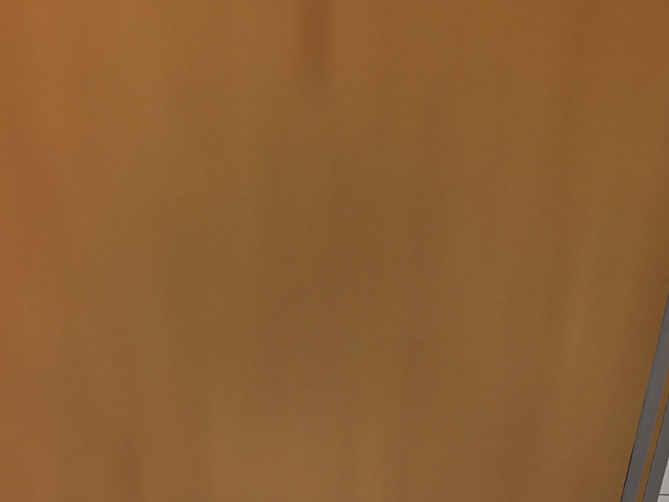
Q1. is the surface at (x=87, y=1) nearer to camera compared to the surface at (x=489, y=231)
Reply YES or NO.
A1. YES.

Q2. is the surface at (x=576, y=132) nearer to camera compared to the surface at (x=170, y=430)
Reply YES or NO.
A2. YES.

Q3. Along the viewing direction, how far away is the surface at (x=346, y=351)?
A3. Around 28.8 inches.

Q4. distance camera the surface at (x=383, y=325)
A4. Around 28.4 inches.

Q5. the depth at the surface at (x=200, y=145)?
A5. Around 25.2 inches.

